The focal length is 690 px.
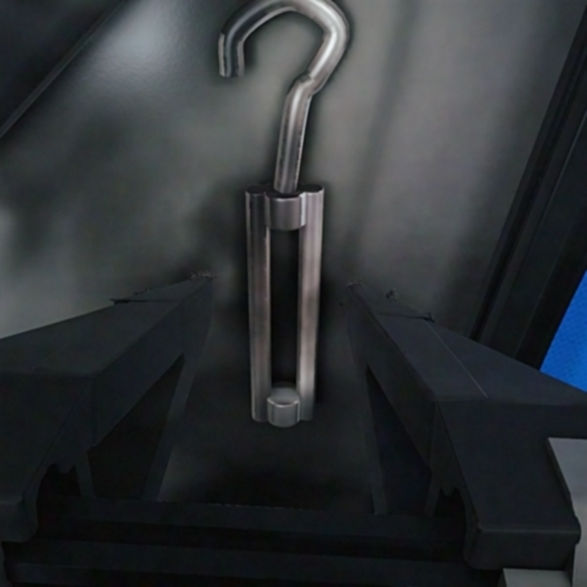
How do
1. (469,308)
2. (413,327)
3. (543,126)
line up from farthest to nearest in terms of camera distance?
1. (469,308)
2. (543,126)
3. (413,327)

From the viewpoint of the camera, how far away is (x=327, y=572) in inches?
3.12

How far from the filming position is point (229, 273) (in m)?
0.177

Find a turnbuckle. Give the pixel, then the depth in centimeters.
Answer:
[302, 207], 15.6 centimeters

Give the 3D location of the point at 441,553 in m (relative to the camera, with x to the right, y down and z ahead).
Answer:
(0.018, 0.032, 0.085)

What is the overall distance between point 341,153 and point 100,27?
5.8cm

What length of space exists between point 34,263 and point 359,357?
0.088 metres

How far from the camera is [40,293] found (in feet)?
0.598

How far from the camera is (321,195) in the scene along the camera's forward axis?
0.515 ft

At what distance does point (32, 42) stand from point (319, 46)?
0.182ft

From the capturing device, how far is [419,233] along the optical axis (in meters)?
0.169

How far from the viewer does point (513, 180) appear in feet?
0.526

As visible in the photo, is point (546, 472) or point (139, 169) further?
point (139, 169)

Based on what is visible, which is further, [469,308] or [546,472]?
[469,308]

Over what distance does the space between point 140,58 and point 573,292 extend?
0.107 m

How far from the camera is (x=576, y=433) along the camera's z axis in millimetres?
86

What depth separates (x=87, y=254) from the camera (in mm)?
175

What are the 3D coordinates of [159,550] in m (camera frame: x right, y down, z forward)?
(-0.016, 0.030, 0.081)
